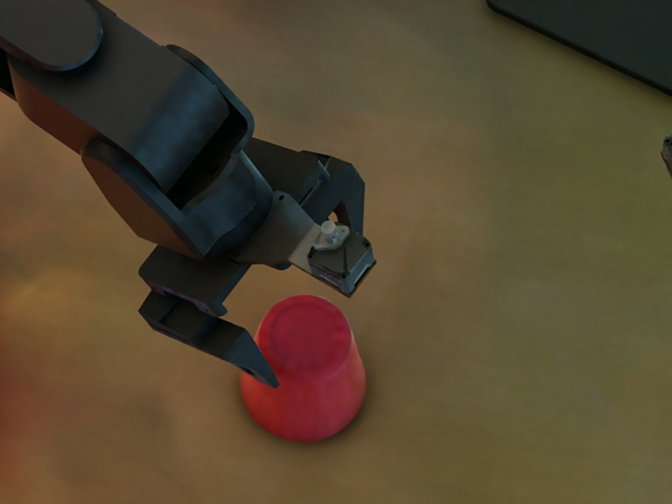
<question>What's the depth to pixel <6, 162>? [m] Digits only.</question>
<answer>1.38</answer>
<question>Taking depth into account, what's the distance between pixel <439, 440> and the crimson plastic cup located at <323, 364>? [m] Digits only.</question>
<answer>0.11</answer>
<question>Please tell me the depth of the crimson plastic cup located at <323, 364> as seen from the camera. [m] Digits only.</question>
<answer>1.25</answer>
<question>What's the camera depth reading for pixel <612, 124>? [m] Digits only.</question>
<answer>1.40</answer>
<question>Are the camera and pixel <192, 202> separated by more than 0.83 m? (Y/N)</question>
<answer>Y</answer>
